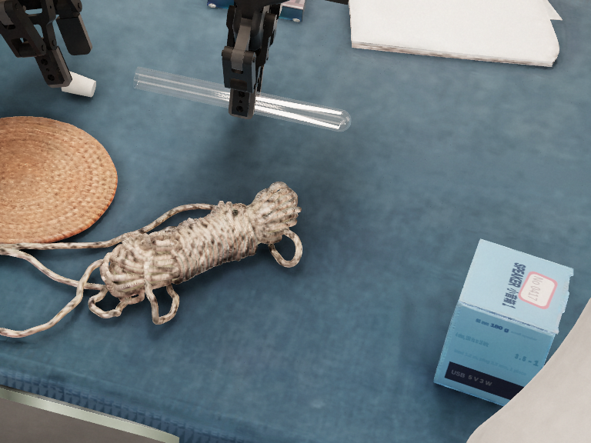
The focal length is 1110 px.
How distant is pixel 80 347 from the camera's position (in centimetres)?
79.8

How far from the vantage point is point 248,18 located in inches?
34.77

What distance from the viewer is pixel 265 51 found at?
3.017 ft

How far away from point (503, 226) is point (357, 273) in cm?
14.9

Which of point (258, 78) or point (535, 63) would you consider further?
point (535, 63)

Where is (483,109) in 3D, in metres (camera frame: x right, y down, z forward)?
(0.182, -0.108, 1.074)

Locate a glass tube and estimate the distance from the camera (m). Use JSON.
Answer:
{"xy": [212, 90], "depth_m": 0.975}

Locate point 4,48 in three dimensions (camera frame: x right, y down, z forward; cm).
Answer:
(-27.4, -16.2, 104.6)

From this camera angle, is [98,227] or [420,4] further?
[420,4]

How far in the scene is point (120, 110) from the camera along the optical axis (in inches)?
39.42

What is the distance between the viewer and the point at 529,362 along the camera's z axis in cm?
77.2

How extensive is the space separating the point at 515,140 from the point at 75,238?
1.397 ft

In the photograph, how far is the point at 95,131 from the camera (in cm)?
97.5

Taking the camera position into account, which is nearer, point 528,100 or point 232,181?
point 232,181

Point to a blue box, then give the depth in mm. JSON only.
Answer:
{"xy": [491, 364], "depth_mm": 784}

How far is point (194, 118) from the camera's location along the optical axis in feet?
3.300

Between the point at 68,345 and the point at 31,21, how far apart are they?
0.968 feet

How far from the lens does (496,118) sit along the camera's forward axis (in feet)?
3.499

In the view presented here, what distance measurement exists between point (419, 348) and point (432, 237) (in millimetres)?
125
